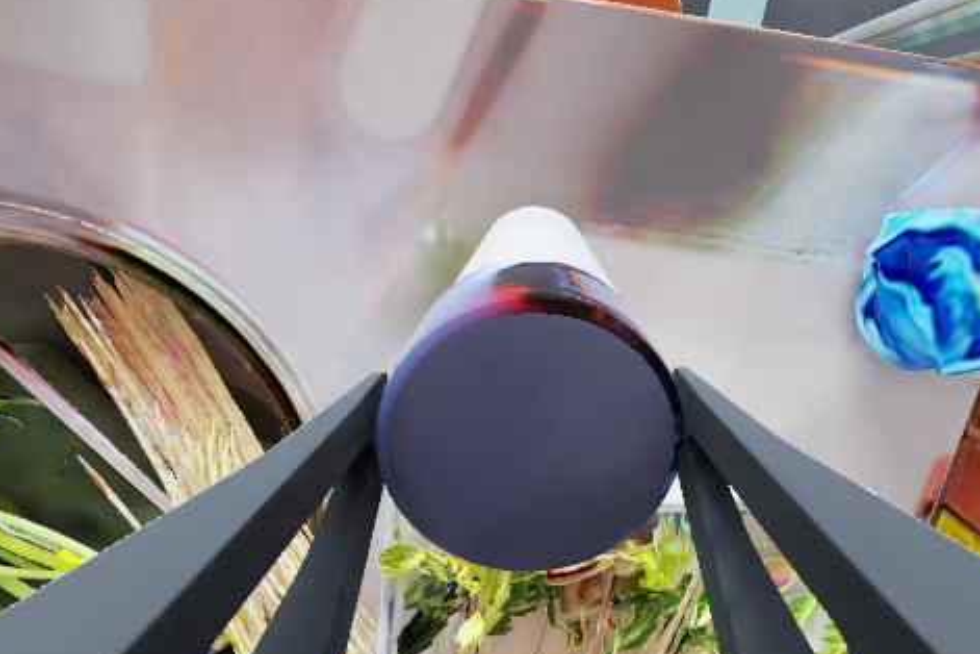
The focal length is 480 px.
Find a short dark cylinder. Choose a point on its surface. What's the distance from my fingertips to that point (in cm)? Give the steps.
Where the fingertips would meet: at (531, 390), depth ≈ 11.0 cm
Short dark cylinder: at (581, 417), depth ≈ 9.5 cm
Ahead = object depth − fingertip depth = 9.5 − 11.0 = -1.5 cm
Right of the fingertips ≈ 1.0 cm
Down from the fingertips ≈ 0.2 cm
Total distance = √(ahead² + right² + down²) = √((-1.5)² + 1.0² + 0.2²) = 1.8 cm
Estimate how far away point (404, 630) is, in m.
0.271
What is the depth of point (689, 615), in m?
0.247
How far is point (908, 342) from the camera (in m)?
0.268
